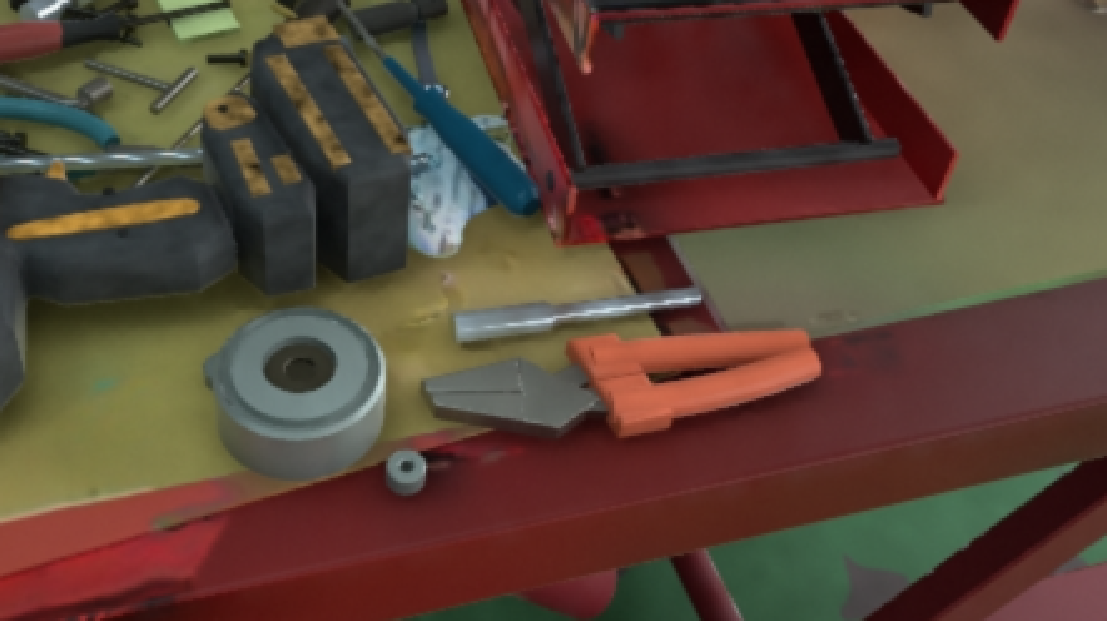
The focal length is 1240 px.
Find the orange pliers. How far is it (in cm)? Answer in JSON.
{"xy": [622, 381], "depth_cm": 56.0}
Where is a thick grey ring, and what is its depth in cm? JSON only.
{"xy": [311, 361], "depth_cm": 53.7}
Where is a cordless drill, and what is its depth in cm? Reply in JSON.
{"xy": [324, 174], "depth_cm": 57.4}
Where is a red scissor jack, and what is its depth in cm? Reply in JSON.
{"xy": [730, 111], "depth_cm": 73.5}
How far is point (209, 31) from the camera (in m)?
0.766
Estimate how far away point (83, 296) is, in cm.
55.8
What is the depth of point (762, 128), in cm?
72.4
